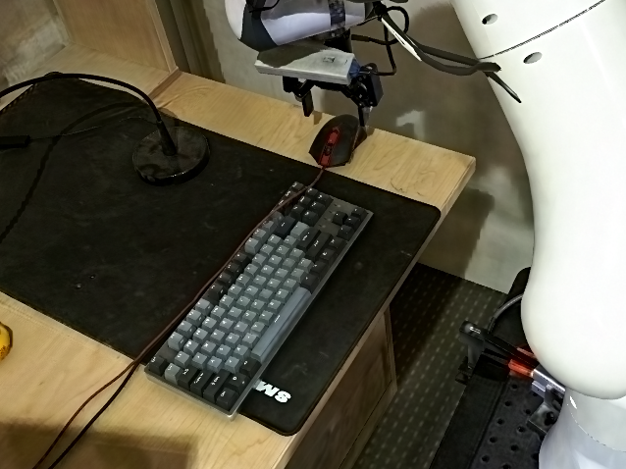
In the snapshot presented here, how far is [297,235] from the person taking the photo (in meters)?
1.116

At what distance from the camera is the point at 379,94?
1.165 metres

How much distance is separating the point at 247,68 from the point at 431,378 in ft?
2.746

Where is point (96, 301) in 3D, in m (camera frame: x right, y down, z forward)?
(-0.295, 0.091, 1.130)

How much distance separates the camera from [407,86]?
5.470ft

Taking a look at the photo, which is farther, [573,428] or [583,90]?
[573,428]

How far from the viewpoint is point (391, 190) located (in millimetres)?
1198

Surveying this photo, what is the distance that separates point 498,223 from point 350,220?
781 mm

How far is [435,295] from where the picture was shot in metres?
2.010

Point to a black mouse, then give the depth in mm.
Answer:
(344, 139), 1243 mm

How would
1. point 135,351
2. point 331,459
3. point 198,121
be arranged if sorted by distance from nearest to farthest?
point 135,351, point 198,121, point 331,459

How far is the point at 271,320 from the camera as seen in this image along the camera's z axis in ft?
3.388

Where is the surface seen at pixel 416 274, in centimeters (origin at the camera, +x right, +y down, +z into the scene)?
(26.5, 10.1, 206.4)

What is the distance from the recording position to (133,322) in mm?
1096

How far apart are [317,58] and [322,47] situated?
2.1 centimetres

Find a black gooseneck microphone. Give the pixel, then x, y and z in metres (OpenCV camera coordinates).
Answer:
(158, 163), at (-0.240, -0.111, 1.273)

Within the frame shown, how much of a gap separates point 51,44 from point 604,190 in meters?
1.320

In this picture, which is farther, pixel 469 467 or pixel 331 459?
pixel 331 459

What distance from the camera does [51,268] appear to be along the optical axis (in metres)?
1.183
